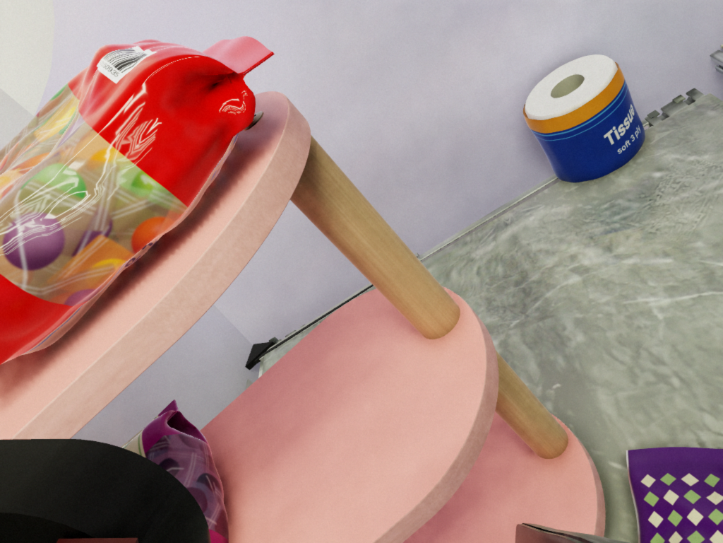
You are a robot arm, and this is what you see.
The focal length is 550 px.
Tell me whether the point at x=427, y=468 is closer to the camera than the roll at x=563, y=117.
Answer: yes
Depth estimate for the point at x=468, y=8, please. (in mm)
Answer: About 604 mm from the camera.
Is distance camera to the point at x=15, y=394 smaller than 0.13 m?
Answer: no
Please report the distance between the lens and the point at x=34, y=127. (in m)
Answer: I'd say 0.253 m.
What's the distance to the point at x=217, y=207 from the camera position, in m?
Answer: The point at x=217, y=207 sits about 0.207 m away.
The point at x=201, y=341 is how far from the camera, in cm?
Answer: Estimated at 78.1 cm.
